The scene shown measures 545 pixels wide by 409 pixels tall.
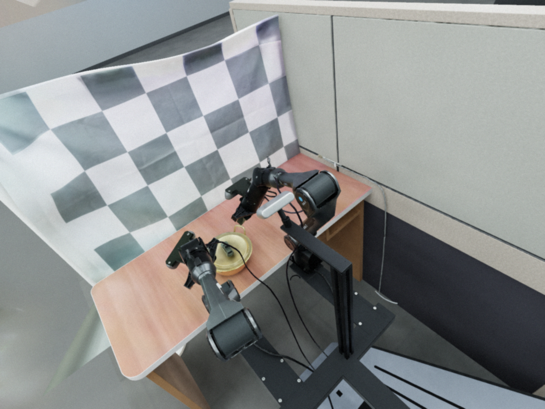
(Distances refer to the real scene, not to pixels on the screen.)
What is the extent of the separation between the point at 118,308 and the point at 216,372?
2.459 feet

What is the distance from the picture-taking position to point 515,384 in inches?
50.38

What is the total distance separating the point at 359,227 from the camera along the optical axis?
58.21 inches

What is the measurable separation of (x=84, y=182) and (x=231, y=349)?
815 millimetres

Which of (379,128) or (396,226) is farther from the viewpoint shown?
(396,226)

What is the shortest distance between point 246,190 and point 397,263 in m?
0.86

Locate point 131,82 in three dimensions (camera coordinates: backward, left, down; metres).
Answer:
(-1.010, 0.462, -0.401)

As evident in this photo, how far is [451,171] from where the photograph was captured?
95.4 cm

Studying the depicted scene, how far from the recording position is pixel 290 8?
3.568 feet

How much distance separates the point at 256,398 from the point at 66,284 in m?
1.63

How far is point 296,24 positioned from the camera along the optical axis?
110.5 cm

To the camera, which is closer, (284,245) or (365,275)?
(284,245)

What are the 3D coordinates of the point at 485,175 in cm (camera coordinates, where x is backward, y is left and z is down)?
(-87.8, -60.5, -8.2)

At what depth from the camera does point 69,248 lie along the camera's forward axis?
114.1 centimetres

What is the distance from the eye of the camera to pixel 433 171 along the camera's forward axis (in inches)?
39.54

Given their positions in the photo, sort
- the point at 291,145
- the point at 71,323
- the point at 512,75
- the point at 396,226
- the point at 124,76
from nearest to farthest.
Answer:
1. the point at 512,75
2. the point at 124,76
3. the point at 396,226
4. the point at 291,145
5. the point at 71,323

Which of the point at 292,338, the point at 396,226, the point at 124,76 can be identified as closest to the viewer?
the point at 124,76

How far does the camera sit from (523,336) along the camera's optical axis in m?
1.10

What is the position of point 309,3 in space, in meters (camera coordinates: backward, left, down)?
(-1.040, -0.124, -0.679)

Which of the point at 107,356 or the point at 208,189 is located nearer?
the point at 208,189

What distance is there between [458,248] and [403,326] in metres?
0.67

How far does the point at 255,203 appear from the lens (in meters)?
1.00

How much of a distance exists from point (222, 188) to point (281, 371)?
0.79m
